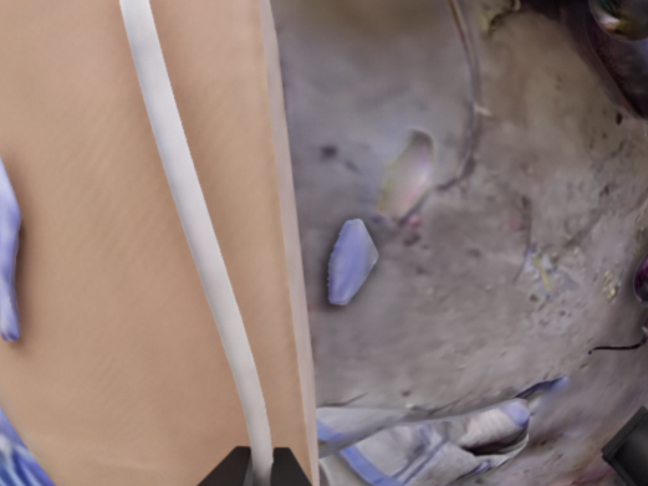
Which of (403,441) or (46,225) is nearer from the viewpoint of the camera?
(46,225)

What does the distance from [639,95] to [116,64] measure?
364mm

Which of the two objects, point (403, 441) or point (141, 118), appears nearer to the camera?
point (141, 118)

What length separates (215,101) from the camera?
0.253ft

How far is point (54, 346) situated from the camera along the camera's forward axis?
0.303 ft

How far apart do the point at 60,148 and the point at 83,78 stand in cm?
1.9

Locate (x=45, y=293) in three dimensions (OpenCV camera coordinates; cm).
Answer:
(-8.1, 1.7, 8.7)

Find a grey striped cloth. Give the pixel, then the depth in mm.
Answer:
(486,431), 309 mm

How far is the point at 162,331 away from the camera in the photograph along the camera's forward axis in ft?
0.307

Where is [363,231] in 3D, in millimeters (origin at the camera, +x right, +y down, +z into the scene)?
(29, -8, 266)

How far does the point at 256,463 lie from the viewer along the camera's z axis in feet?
0.231

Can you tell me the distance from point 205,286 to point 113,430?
0.094 meters

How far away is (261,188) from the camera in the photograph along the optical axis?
85 millimetres

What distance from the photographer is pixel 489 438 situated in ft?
1.007

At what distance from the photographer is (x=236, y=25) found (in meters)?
0.072

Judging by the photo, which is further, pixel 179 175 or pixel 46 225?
pixel 46 225

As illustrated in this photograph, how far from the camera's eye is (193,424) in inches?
4.15

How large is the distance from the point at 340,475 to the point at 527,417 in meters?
0.192
